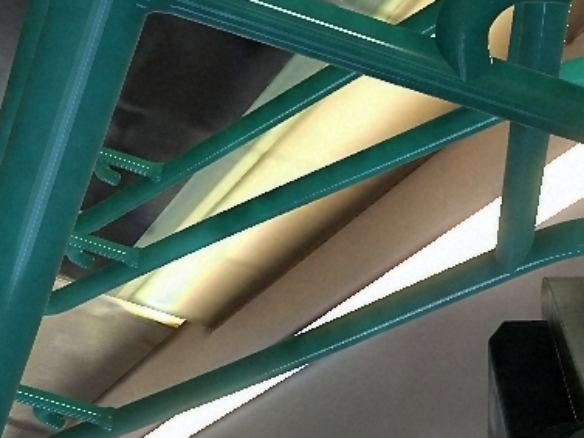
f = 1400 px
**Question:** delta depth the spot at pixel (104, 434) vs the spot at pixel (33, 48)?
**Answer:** ~16.0 cm

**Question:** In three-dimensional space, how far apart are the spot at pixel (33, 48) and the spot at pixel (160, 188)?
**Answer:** ~22.7 cm

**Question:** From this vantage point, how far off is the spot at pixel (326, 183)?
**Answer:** ~40.0 cm

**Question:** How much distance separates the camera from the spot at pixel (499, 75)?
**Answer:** ~13.4 cm

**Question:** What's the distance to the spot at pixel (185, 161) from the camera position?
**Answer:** ~48.4 cm

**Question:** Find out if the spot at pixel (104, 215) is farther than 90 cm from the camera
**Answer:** No

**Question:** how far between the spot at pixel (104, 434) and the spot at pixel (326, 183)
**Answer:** ~10.6 cm

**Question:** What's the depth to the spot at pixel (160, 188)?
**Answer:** ~49.7 cm

